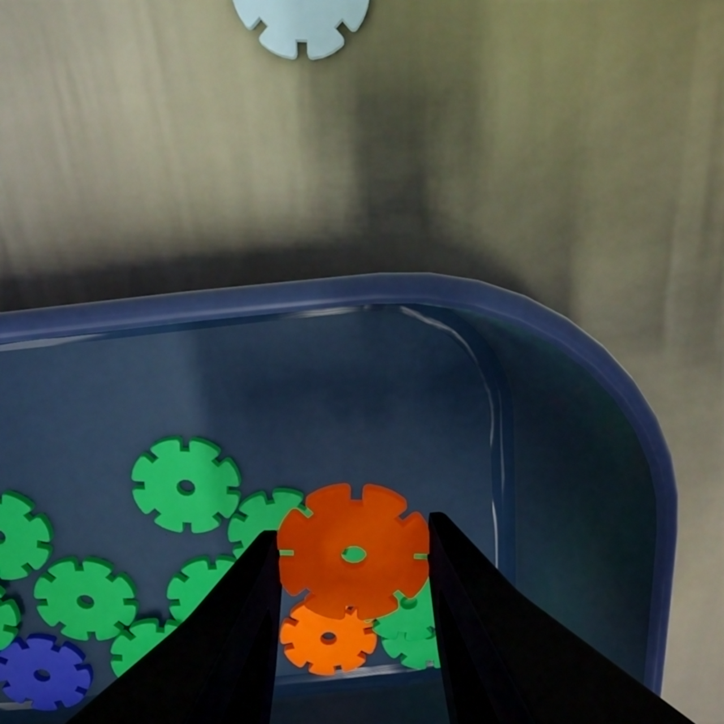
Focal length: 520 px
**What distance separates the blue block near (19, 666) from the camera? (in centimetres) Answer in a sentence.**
The scene depth at the blue block near (19, 666) is 17.9 centimetres.

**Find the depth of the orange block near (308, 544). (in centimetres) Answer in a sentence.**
The distance from the camera to the orange block near (308, 544) is 10.6 centimetres.

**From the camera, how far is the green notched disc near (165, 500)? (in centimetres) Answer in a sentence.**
The distance from the camera to the green notched disc near (165, 500) is 16.0 centimetres.

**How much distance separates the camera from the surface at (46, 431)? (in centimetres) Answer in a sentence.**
Along the camera's viewing axis, the surface at (46, 431) is 15.4 centimetres out.

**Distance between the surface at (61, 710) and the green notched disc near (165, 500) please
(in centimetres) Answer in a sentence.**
The vector from the surface at (61, 710) to the green notched disc near (165, 500) has a length of 9.9 centimetres.

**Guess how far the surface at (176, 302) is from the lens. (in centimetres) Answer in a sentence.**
The surface at (176, 302) appears at a camera distance of 7.8 centimetres.

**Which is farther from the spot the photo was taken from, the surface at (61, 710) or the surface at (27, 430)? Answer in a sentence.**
Of the pair the surface at (61, 710) and the surface at (27, 430), the one farther out is the surface at (61, 710).

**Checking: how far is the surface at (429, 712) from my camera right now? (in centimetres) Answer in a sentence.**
In camera coordinates, the surface at (429, 712) has a depth of 17.5 centimetres.

